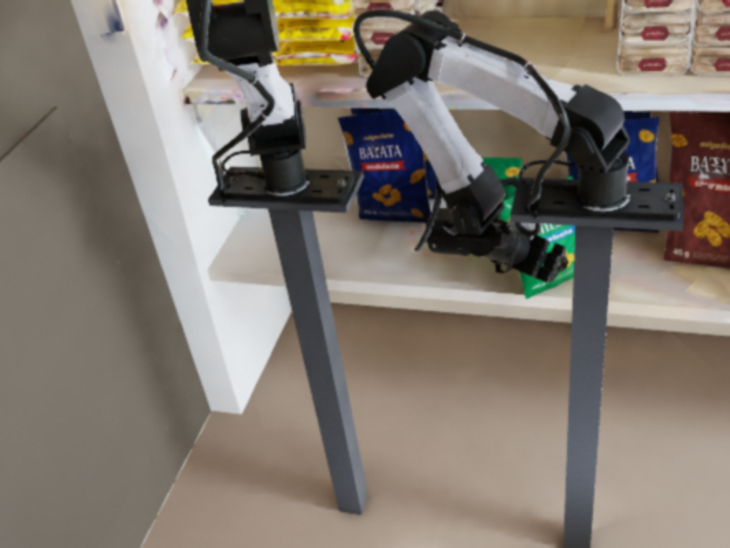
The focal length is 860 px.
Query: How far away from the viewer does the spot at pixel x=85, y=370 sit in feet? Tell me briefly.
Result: Roughly 5.1ft from the viewpoint.
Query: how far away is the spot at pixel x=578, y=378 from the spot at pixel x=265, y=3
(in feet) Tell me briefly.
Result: Just about 2.6ft.
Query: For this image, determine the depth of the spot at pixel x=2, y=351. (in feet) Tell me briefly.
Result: I'd say 4.4ft.
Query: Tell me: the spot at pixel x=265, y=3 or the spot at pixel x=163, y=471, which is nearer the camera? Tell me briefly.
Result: It's the spot at pixel x=265, y=3.
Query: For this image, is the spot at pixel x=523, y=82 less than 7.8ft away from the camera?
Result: yes
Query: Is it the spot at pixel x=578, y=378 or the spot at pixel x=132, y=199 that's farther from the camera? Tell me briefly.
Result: the spot at pixel x=132, y=199
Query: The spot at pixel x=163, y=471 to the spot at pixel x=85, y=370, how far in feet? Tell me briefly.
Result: Close to 1.4ft.
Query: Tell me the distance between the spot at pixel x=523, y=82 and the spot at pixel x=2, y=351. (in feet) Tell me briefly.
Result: I'd say 2.9ft.
